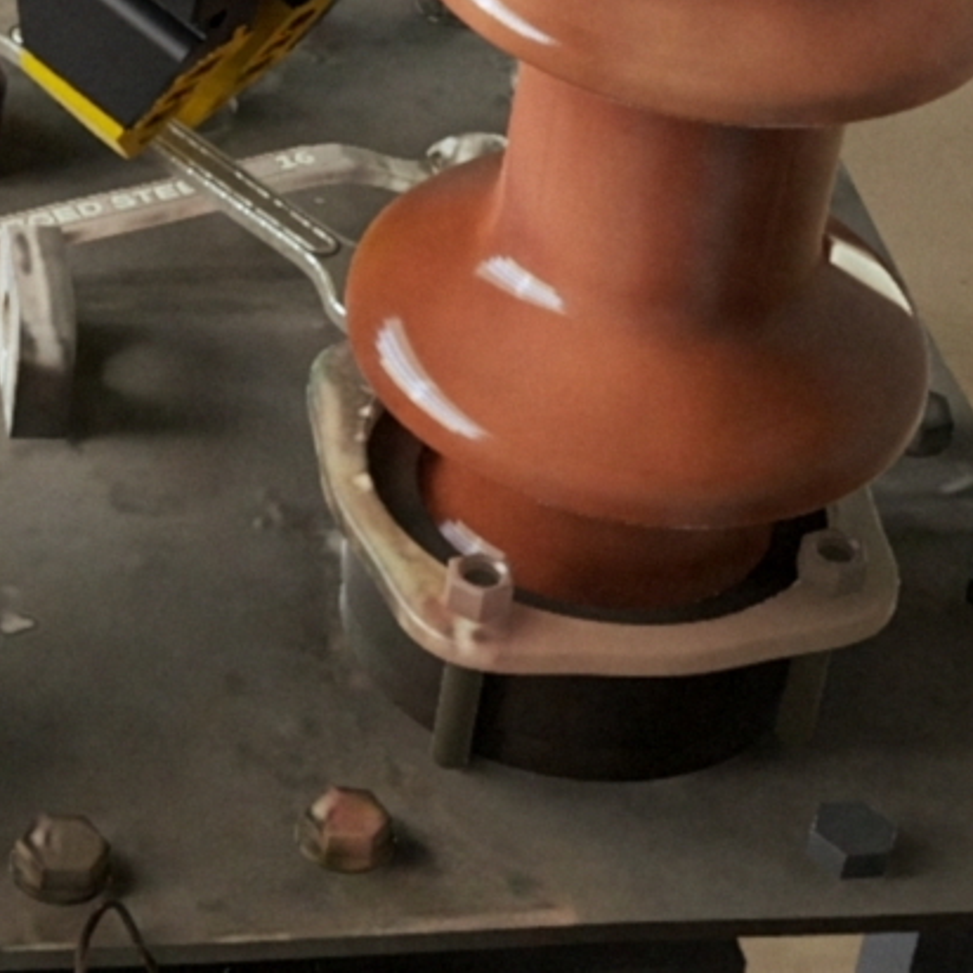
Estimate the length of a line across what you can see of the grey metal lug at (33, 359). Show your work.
True span ≈ 5.6 cm
Endpoints: (33, 224), (33, 438)
Span in the image = 438 - 224 = 214 px
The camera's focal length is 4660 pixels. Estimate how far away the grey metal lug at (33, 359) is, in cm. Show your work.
Depth = focal length × true span / span in the image = 4660 × 5.6 / 214 = 121.9 cm
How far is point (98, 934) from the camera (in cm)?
102.7
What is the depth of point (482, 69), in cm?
134.4
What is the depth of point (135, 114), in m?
1.111
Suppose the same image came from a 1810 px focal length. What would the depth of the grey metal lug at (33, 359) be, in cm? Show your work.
Depth = focal length × true span / span in the image = 1810 × 5.6 / 214 = 47.4 cm
